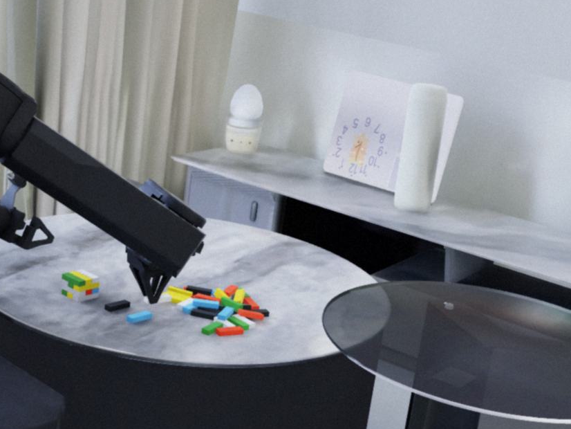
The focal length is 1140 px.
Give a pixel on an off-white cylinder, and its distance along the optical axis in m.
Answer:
[417, 194], 2.978 m

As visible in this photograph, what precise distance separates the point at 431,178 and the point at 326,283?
0.61 meters

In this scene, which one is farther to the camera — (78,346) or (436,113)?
(436,113)

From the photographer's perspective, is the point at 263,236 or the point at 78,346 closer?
the point at 78,346

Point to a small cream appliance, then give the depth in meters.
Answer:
(240, 117), 3.353 meters

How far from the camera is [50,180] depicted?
169.9 centimetres

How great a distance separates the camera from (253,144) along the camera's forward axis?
11.101ft

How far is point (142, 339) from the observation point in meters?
2.06

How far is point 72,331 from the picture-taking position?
205.5 cm

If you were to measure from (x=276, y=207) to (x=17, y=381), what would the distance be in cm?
126.6

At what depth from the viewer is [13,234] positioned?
7.442 feet

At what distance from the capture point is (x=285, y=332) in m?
2.19

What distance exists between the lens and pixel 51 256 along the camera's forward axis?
95.38 inches

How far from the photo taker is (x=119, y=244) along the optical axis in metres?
2.56

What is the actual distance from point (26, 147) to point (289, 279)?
0.93 metres

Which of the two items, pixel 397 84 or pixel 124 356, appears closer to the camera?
pixel 124 356

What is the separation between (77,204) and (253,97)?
166.1 cm

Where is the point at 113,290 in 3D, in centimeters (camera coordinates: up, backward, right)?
(-15.2, -227.7, -34.2)

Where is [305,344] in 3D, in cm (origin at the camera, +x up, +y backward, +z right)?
(-24.5, -214.5, 3.7)
